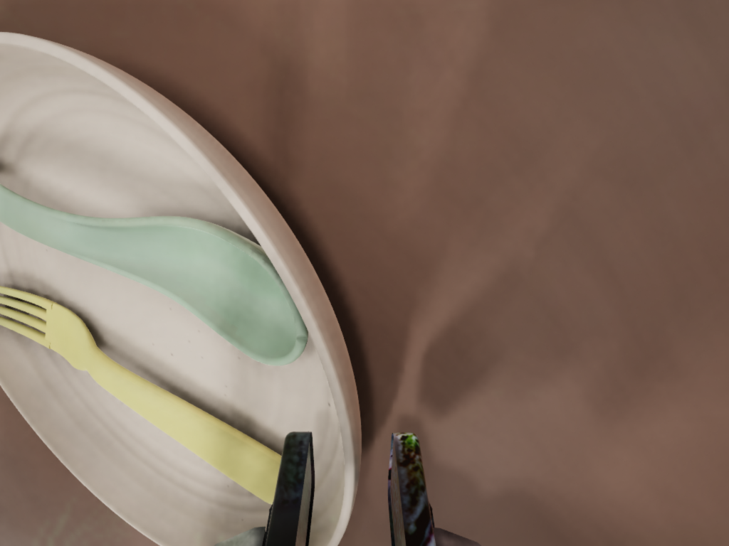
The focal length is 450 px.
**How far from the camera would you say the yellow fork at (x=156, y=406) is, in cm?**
Roughly 17.2 cm.

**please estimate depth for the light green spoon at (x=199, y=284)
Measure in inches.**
Roughly 5.5 in.

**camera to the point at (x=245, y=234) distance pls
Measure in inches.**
Roughly 5.1 in.

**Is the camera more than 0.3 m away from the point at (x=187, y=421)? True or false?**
False.

